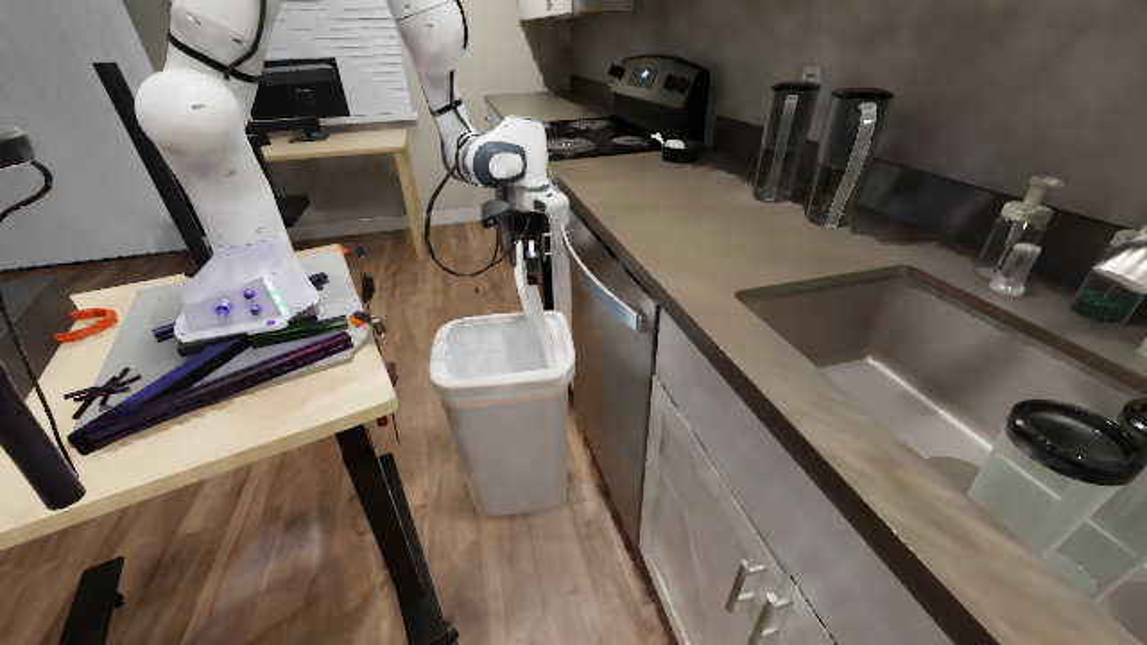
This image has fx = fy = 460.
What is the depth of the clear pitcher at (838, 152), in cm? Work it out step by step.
Real size ≈ 10.3 cm
Edge pixels: (819, 146), (870, 163)
Apparent size = √((870 − 819)² + (163 − 146)²) = 54 px
Distance from the camera = focal length × real size ÷ apparent size = 460 × 10.3 ÷ 54 = 87.7 cm
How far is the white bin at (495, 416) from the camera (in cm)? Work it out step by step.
Real size ≈ 35.8 cm
Edge pixels: (442, 407), (575, 361)
Apparent size = √((575 − 442)² + (407 − 361)²) = 141 px
Distance from the camera = focal length × real size ÷ apparent size = 460 × 35.8 ÷ 141 = 116.8 cm
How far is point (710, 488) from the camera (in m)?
0.762
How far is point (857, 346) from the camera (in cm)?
95.4
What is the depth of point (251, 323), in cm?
79.2
